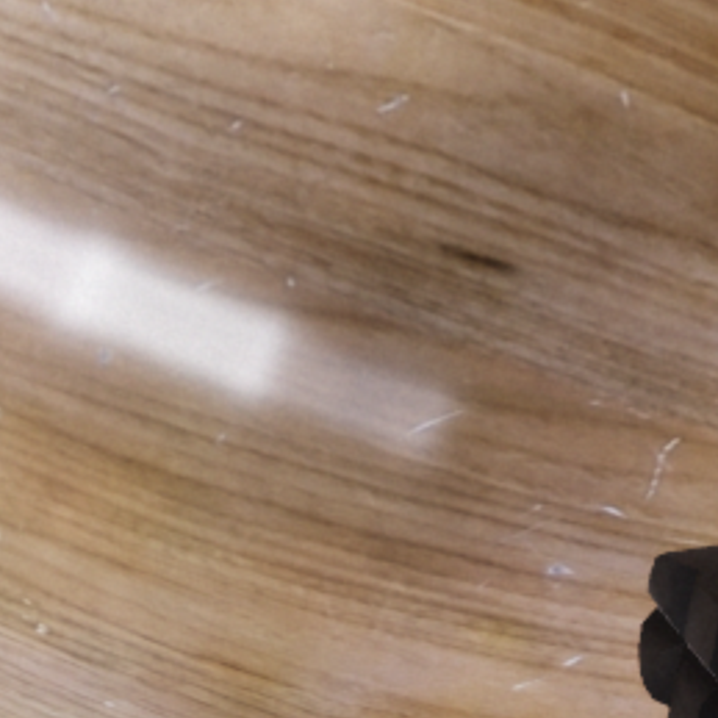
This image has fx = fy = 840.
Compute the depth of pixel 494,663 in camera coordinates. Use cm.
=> 25.6 cm
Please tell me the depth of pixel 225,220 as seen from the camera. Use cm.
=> 22.2 cm
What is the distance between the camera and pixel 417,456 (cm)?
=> 23.9 cm
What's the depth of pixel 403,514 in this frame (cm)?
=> 24.3 cm
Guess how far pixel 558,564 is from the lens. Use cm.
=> 24.9 cm
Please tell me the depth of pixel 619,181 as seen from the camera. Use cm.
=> 22.5 cm
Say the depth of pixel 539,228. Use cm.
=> 22.7 cm
